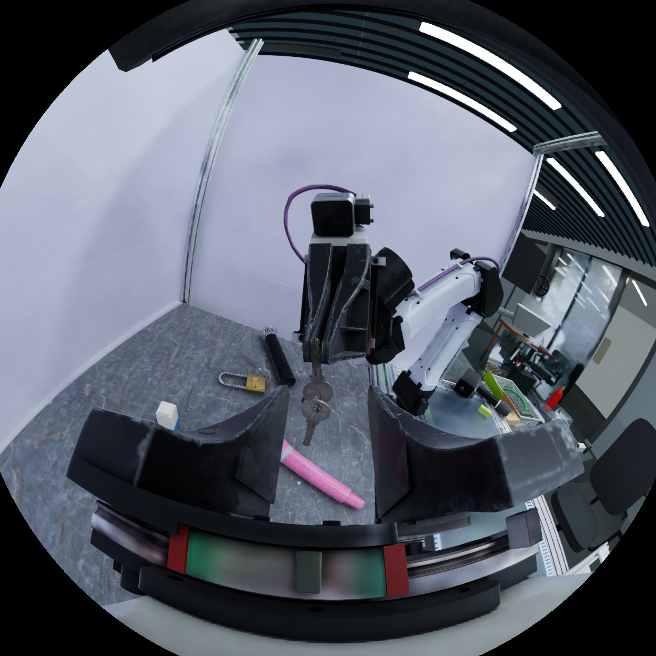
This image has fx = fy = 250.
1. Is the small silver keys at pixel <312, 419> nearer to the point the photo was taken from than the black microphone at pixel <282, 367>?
yes
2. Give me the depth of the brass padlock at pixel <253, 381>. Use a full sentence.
The brass padlock at pixel <253, 381> is at a depth of 56.3 cm.
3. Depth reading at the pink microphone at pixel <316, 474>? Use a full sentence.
The depth of the pink microphone at pixel <316, 474> is 38.1 cm.
